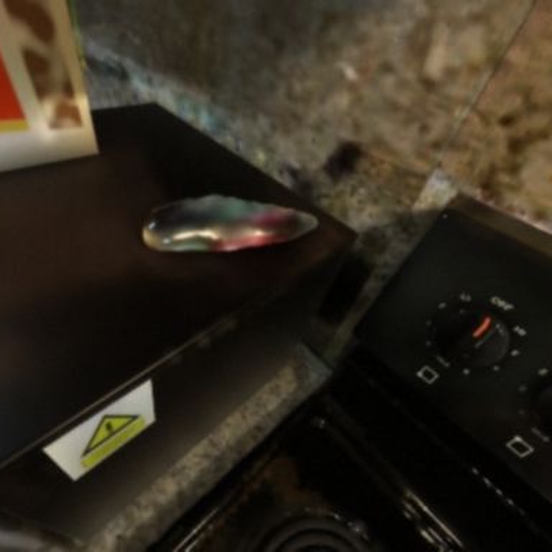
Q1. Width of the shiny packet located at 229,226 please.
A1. approx. 1.9 inches

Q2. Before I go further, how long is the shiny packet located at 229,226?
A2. approx. 6.1 inches

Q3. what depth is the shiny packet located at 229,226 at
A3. approx. 9.9 inches

